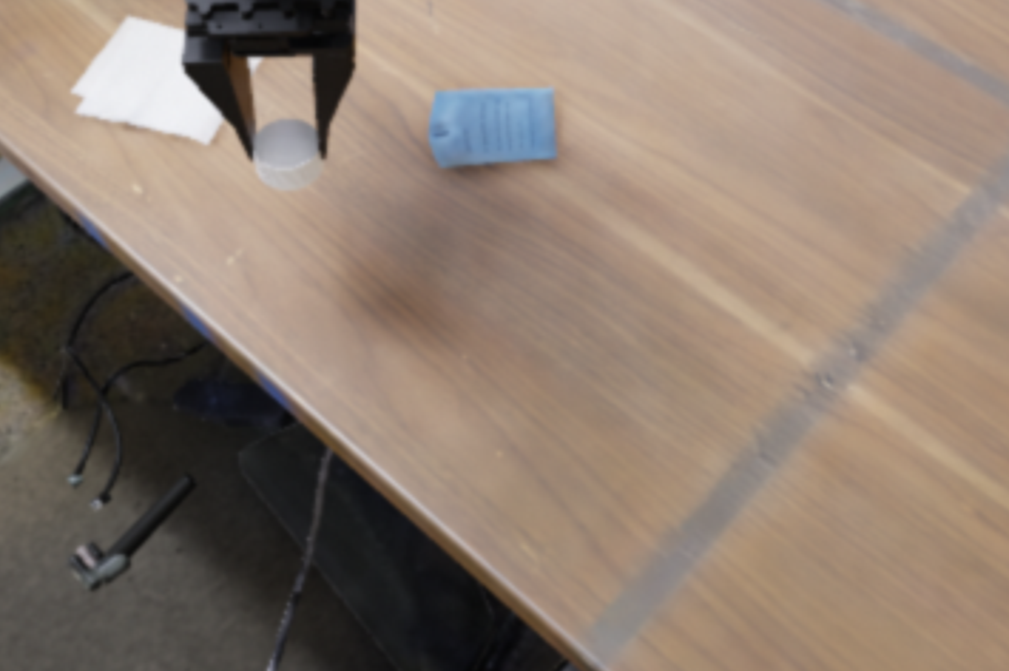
I need the width of the blue flat rectangle.
[a] 15.5 centimetres
[b] 4.3 centimetres
[c] 29.5 centimetres
[d] 8.1 centimetres
[d]

Estimate the distance from the camera to the blue flat rectangle.
[a] 39.5 centimetres
[b] 84.3 centimetres
[b]

